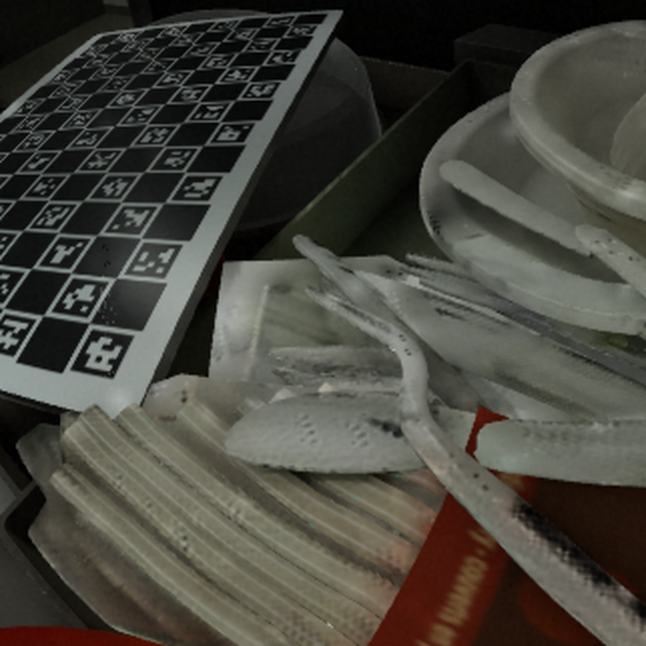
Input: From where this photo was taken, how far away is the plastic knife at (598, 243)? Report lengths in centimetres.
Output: 13.9 cm
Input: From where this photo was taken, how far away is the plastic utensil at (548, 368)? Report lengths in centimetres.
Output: 14.1 cm
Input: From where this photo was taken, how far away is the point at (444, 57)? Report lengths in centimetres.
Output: 36.2 cm
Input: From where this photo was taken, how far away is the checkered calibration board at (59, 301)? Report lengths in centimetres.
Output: 17.7 cm
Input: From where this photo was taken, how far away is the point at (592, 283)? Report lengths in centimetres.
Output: 13.8 cm
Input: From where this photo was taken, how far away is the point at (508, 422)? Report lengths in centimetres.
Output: 11.6 cm
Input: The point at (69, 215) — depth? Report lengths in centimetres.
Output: 21.0 cm
